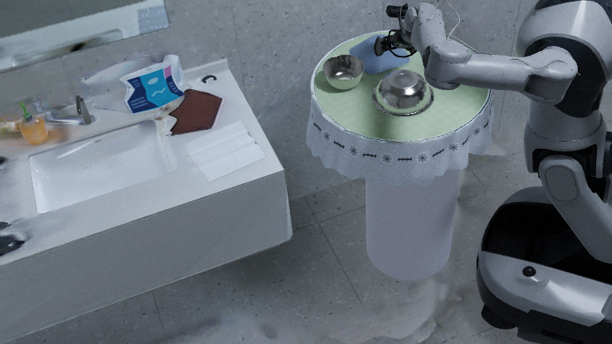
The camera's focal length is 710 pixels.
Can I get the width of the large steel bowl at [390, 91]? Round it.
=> 0.2 m
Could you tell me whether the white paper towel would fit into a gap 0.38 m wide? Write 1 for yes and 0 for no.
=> 1
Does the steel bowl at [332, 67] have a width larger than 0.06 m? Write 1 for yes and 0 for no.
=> 1
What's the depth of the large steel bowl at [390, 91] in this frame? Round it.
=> 2.4 m
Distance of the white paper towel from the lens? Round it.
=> 2.4 m
